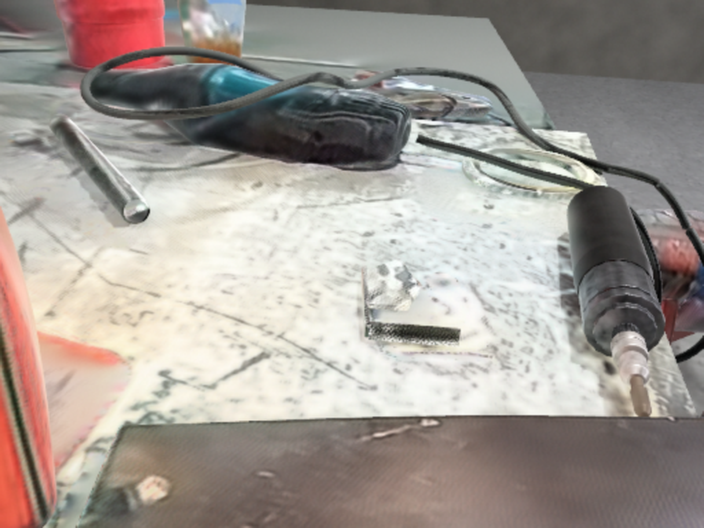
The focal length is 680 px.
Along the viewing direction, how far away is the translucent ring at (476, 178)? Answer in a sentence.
The camera is separated from the translucent ring at (476, 178) by 607 millimetres.
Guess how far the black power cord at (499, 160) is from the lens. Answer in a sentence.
The depth at the black power cord at (499, 160) is 620 millimetres.
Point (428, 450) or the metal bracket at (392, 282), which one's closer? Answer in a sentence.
Of the two, the metal bracket at (392, 282) and point (428, 450), the one nearest the camera is point (428, 450).
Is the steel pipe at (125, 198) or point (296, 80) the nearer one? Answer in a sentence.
For the steel pipe at (125, 198) versus point (296, 80), closer to the camera is the steel pipe at (125, 198).
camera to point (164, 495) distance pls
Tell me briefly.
Point (164, 495) has a depth from the camera of 257 millimetres.
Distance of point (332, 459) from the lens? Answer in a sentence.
Relative to the camera, point (332, 459) sits at a depth of 268 millimetres.
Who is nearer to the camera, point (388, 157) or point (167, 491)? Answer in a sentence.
Looking at point (388, 157) and point (167, 491), the camera sits closer to point (167, 491).
